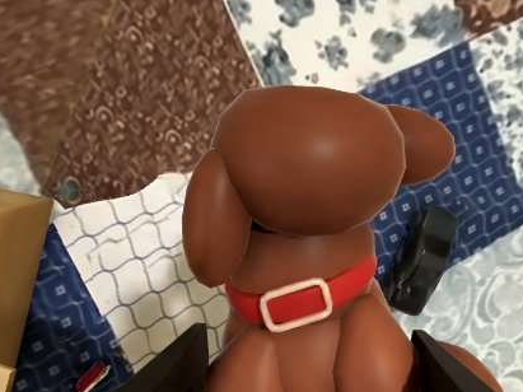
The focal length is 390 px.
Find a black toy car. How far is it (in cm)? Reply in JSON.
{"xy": [412, 269], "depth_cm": 34.7}
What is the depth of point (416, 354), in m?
0.09
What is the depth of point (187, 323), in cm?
33.8
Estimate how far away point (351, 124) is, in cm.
7.7
